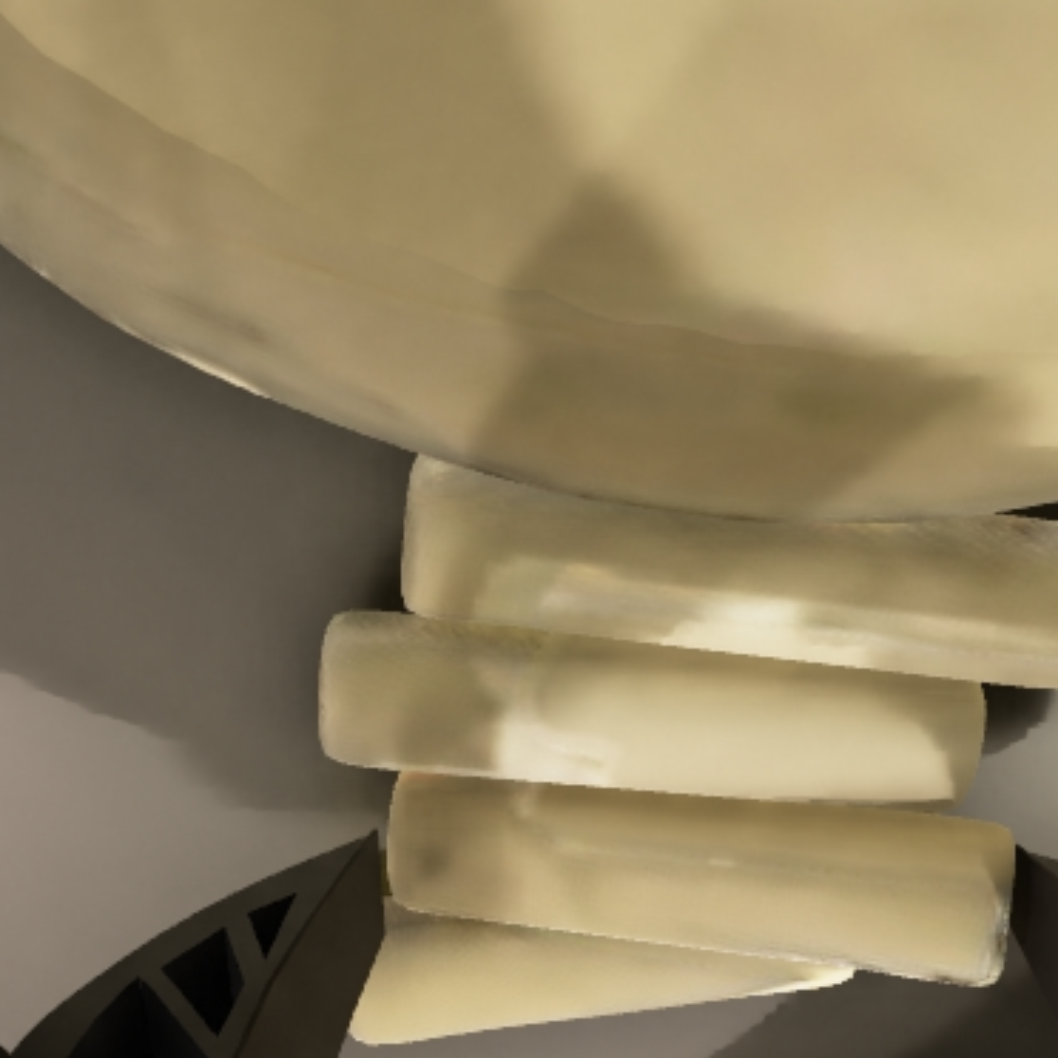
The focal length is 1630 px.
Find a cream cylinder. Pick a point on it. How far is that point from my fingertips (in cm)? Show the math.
Where the fingertips would meet: pixel (698, 882), depth: about 20.5 cm
Cream cylinder: pixel (672, 888), depth: about 20.2 cm
Forward = object depth - fingertip depth = 20.2 - 20.5 = -0.3 cm
Right of the fingertips: about -0.3 cm
Down from the fingertips: about 0.1 cm
Total distance = sqrt(forward^2 + right^2 + down^2) = sqrt((-0.3)^2 + (-0.3)^2 + 0.1^2) = 0.4 cm
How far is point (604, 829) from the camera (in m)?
0.203
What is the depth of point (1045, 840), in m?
0.228
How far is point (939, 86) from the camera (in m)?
0.135
